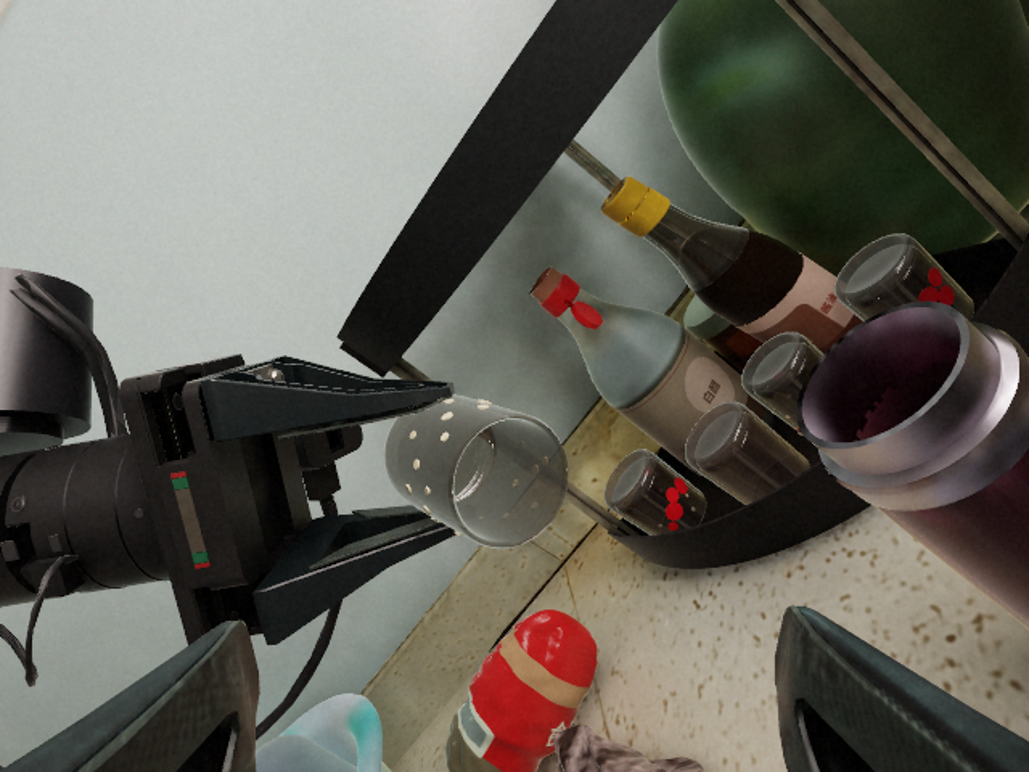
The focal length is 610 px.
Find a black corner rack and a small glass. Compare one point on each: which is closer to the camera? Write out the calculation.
Black corner rack: pixel (560, 86), depth ~ 30.7 cm
Small glass: pixel (444, 476), depth ~ 18.5 cm
Compare the depths: 18.5 < 30.7
Closer: small glass
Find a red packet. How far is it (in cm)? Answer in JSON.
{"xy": [494, 735], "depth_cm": 46.1}
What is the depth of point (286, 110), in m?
0.55
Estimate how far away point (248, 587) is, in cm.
24.6
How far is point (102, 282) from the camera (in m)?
0.57
